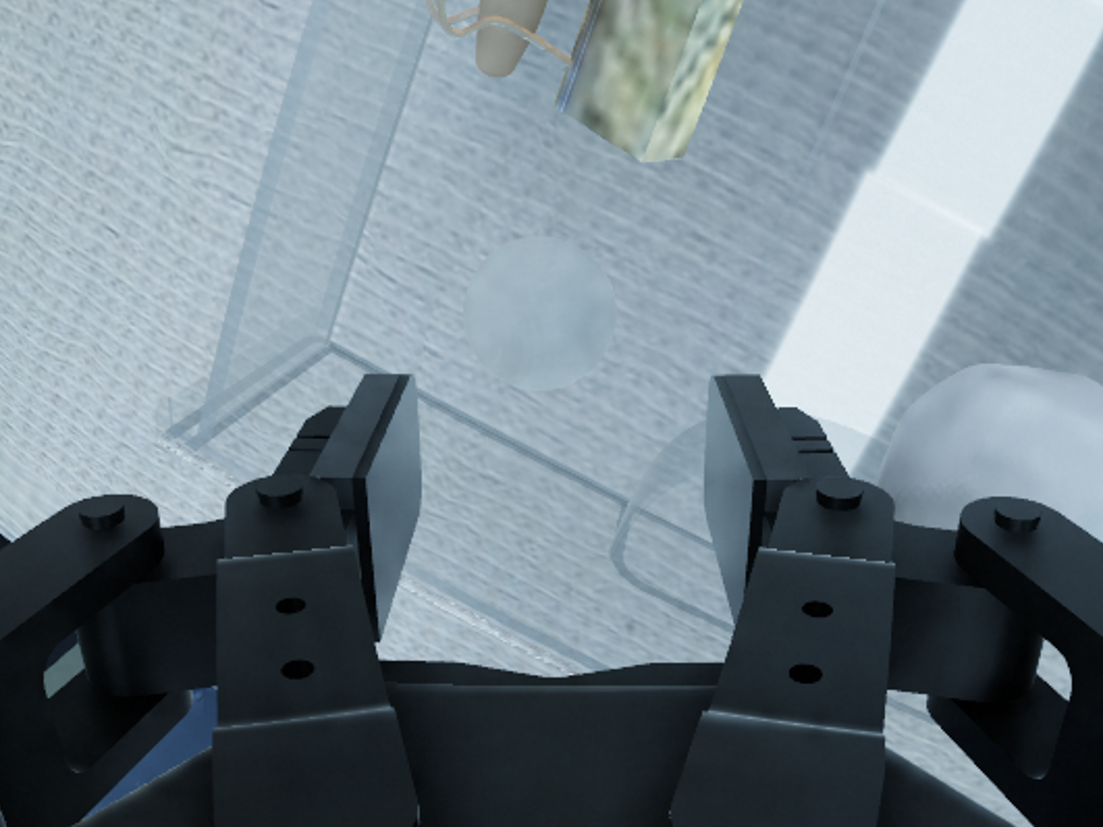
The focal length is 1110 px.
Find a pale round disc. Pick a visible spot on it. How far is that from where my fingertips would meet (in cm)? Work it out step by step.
Where the fingertips would meet: pixel (562, 452), depth: about 15.4 cm
Pale round disc: pixel (563, 329), depth: about 16.8 cm
Forward = object depth - fingertip depth = 16.8 - 15.4 = 1.4 cm
Right of the fingertips: about 0.0 cm
Down from the fingertips: about -1.7 cm
Straight-line distance = sqrt(forward^2 + right^2 + down^2) = sqrt(1.4^2 + 0.0^2 + (-1.7)^2) = 2.2 cm
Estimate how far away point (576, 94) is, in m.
0.175
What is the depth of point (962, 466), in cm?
14.3
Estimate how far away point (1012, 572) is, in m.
0.098
